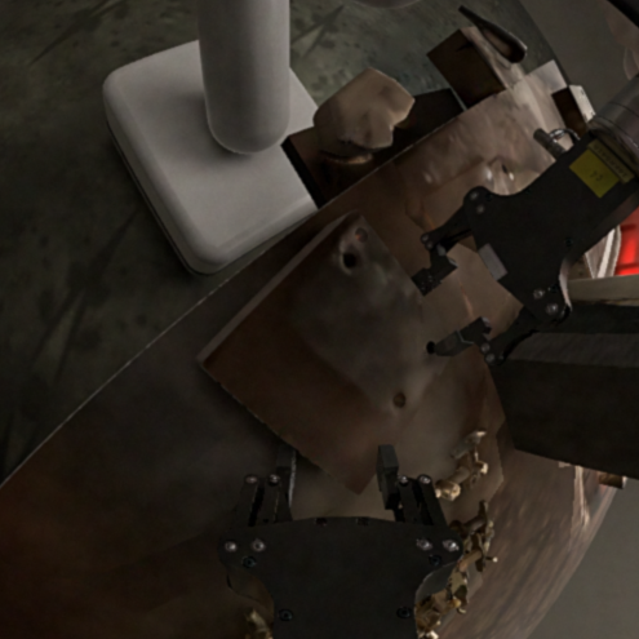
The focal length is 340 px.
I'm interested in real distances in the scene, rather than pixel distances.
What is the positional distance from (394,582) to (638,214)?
0.69m

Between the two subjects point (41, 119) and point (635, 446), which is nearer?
point (635, 446)

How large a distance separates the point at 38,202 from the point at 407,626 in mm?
1118

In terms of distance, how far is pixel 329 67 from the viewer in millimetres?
1100

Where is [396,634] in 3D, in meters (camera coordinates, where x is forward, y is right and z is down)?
(0.069, 0.023, 0.094)

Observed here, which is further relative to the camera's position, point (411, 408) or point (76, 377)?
point (76, 377)

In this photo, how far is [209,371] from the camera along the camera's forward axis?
0.14 m

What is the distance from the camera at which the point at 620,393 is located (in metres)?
0.17

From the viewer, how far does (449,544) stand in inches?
4.00

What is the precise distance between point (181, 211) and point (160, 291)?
321 millimetres

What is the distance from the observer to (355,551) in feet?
0.34

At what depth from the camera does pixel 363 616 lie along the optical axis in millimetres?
77

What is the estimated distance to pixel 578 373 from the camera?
0.20 metres

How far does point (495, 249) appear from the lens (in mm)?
165

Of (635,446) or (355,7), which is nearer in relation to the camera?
(635,446)

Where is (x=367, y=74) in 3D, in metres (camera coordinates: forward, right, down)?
(0.252, 0.045, -0.220)

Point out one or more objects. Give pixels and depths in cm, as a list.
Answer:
- black lever handle (500,36): 26.2 cm
- metal plate (368,351): 18.3 cm

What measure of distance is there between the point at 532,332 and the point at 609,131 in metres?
0.11
